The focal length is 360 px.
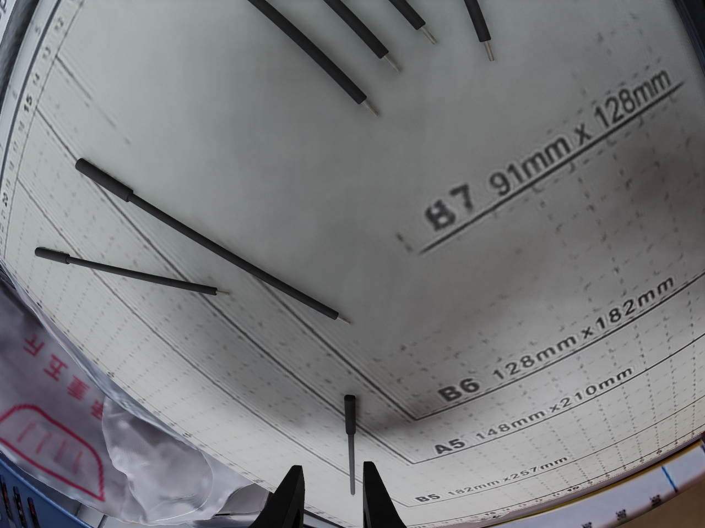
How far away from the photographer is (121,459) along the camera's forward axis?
7.63 inches

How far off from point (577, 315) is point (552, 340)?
10mm

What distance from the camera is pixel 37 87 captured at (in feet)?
0.23

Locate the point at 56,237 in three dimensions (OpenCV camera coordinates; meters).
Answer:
(-0.108, -0.010, 0.101)

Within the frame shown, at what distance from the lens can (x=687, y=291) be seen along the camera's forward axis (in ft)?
0.24

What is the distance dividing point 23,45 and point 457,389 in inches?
6.93

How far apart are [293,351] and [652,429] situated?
0.16 metres

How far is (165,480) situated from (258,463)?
0.11 m

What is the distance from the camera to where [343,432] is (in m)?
0.13

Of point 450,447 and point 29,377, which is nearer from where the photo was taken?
point 450,447

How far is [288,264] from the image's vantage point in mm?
89

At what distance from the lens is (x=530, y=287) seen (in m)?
0.08

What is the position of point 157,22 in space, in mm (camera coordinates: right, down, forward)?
(-44, -54, 60)

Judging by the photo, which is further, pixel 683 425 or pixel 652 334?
pixel 683 425

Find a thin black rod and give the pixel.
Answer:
[351, 412]

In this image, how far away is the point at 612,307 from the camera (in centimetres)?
8.0

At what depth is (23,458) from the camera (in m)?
0.14

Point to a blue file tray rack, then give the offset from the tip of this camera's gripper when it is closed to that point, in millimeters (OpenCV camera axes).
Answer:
(43, 510), offset (-213, 103, 34)
